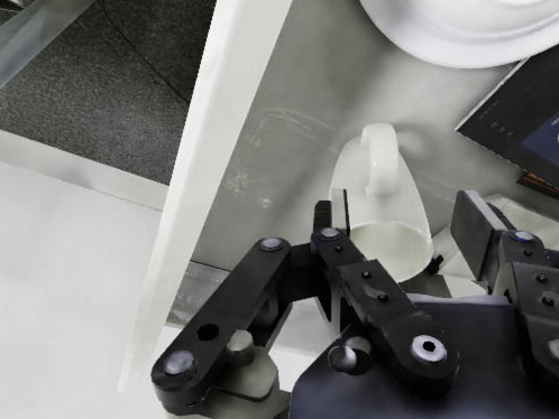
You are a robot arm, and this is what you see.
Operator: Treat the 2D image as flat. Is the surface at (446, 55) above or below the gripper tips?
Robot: above
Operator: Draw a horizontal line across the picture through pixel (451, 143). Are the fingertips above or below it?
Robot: below
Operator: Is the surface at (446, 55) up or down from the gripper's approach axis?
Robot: up
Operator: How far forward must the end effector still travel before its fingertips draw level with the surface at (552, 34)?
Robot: 9.7 centimetres
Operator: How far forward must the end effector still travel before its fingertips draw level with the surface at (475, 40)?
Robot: 9.7 centimetres
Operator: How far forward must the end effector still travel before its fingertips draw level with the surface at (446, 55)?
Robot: 10.4 centimetres
